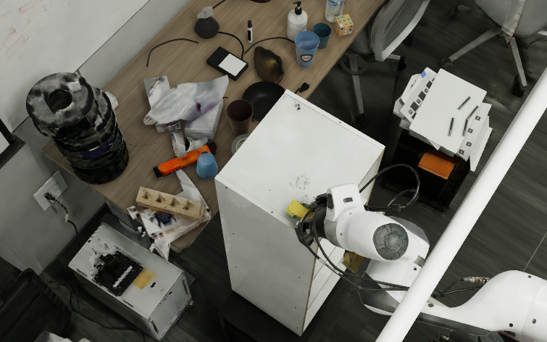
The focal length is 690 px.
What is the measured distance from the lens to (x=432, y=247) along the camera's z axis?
10.075 ft

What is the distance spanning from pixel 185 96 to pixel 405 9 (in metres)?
1.030

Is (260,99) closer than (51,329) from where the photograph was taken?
Yes

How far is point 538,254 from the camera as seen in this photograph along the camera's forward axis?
306.0cm

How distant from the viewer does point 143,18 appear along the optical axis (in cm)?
255.4

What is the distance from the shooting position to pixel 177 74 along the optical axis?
2602 millimetres

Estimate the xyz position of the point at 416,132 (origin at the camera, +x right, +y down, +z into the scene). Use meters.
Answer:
(0.538, -0.146, 2.589)

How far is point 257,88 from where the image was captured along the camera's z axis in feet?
8.337

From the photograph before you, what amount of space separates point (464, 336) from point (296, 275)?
545 millimetres

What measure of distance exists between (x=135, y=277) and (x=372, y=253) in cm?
152.3

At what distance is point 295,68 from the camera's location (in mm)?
2621

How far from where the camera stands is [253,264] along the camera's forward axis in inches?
80.34

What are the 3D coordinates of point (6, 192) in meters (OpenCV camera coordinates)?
(-0.933, 0.074, 2.437)

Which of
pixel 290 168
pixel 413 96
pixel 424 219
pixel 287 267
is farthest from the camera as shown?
pixel 424 219

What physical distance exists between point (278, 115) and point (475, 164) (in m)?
1.136

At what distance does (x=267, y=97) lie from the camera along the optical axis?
255.6cm

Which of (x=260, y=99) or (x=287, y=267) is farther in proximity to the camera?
(x=260, y=99)
